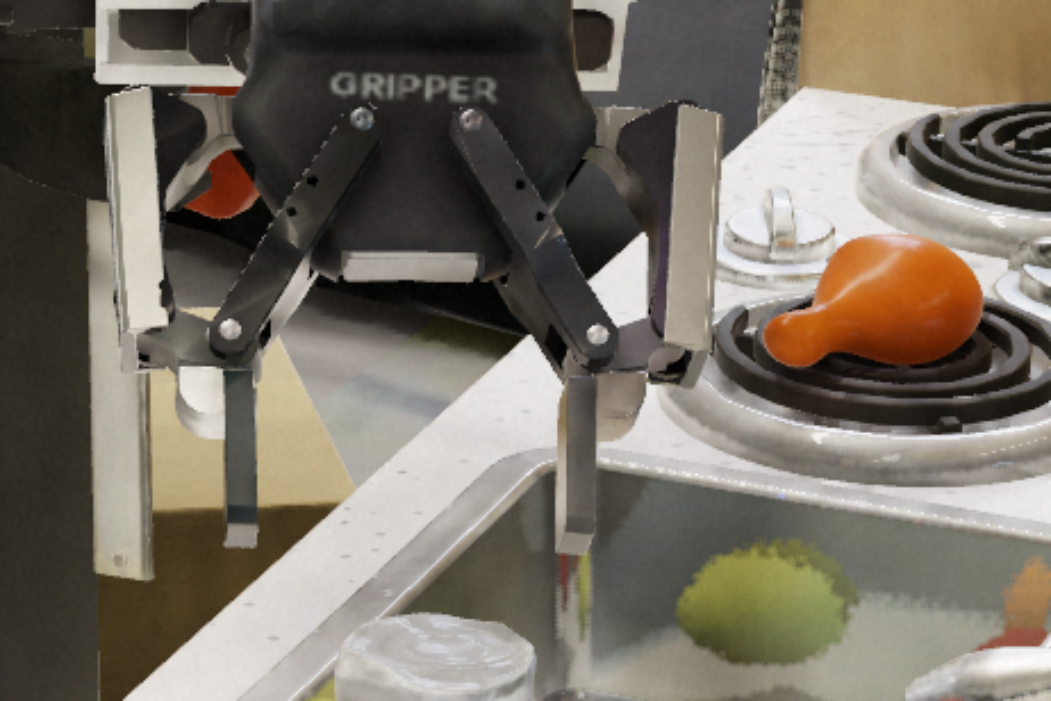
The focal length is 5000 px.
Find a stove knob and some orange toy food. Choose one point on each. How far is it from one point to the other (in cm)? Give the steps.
Stove knob: at (792, 228), depth ≈ 153.6 cm
Orange toy food: at (915, 287), depth ≈ 142.0 cm
Gap across the image ≈ 3.2 cm
Depth gap = 153.6 − 142.0 = 11.6 cm
Straight-line distance = √(gap across the image² + depth gap²) = √(3.2² + 11.6²) = 12.0 cm
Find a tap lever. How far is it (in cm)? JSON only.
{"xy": [956, 688], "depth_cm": 118.5}
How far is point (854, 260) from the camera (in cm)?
143.1
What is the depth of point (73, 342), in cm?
163.8
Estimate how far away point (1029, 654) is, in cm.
118.3
